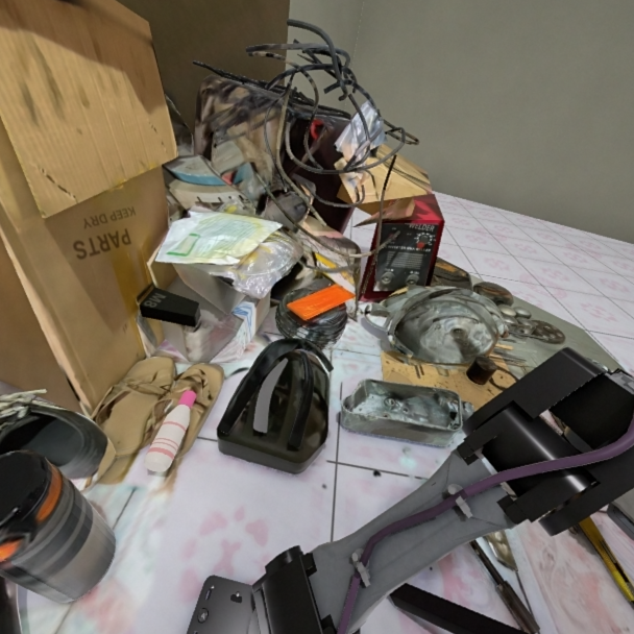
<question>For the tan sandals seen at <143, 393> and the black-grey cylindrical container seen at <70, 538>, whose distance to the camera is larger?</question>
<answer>the tan sandals</answer>
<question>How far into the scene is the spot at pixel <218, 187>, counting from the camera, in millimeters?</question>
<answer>660 millimetres</answer>
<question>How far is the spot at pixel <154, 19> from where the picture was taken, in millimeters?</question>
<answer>610 millimetres</answer>
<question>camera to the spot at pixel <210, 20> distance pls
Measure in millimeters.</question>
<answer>713 millimetres</answer>
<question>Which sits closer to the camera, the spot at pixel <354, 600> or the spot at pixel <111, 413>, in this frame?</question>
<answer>the spot at pixel <354, 600></answer>
